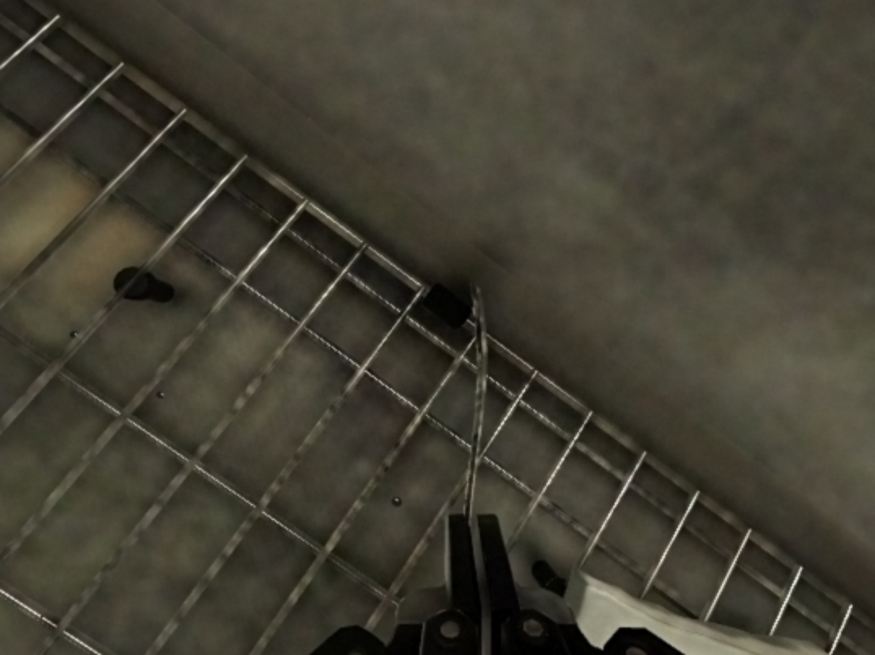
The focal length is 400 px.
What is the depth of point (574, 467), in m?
0.173
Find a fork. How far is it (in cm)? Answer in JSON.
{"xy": [477, 319], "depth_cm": 12.0}
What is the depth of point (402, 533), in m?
0.165
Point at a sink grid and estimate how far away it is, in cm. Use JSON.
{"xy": [459, 316], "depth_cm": 15.1}
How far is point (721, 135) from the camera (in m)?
0.059
